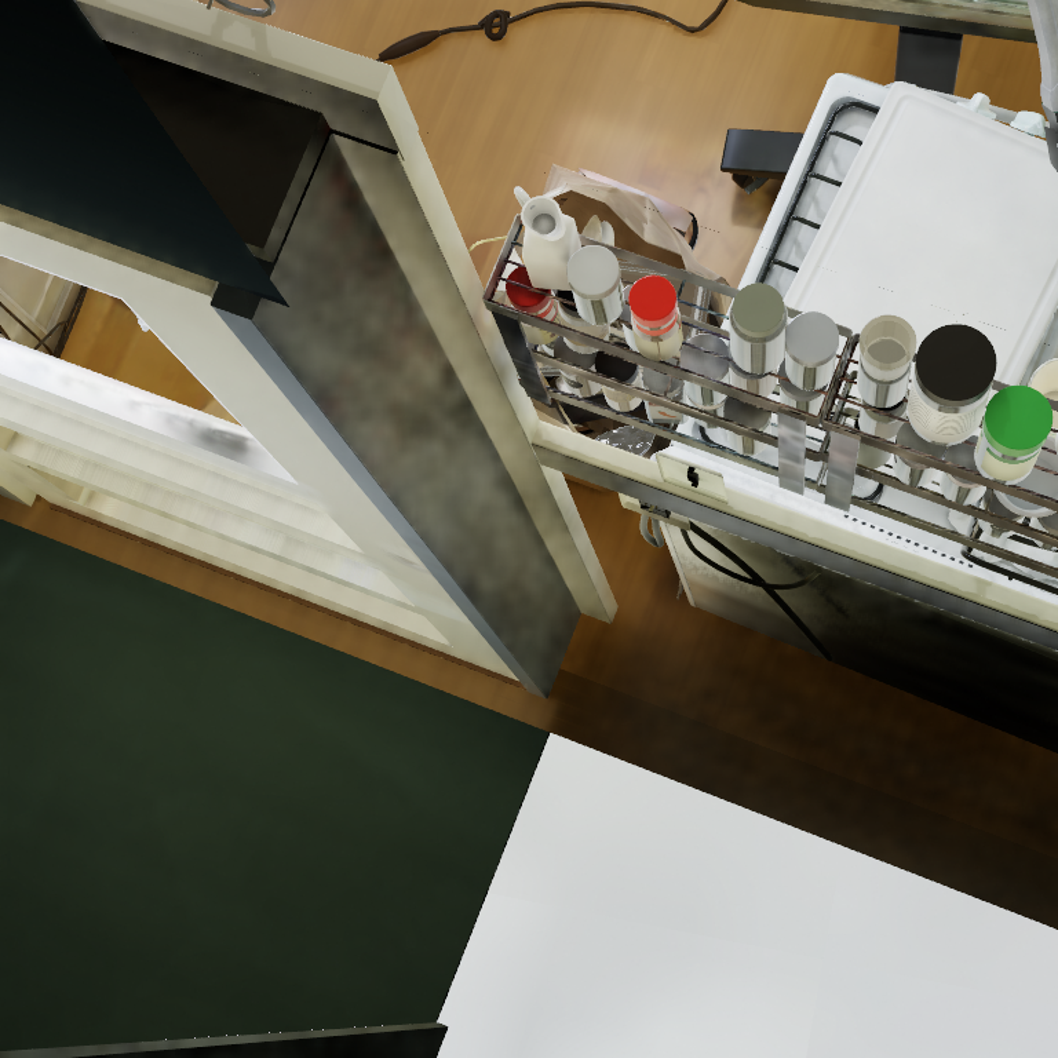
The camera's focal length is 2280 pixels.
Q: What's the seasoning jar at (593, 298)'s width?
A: Approx. 0.04 metres.
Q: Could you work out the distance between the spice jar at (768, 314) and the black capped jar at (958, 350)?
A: Approx. 0.16 metres.
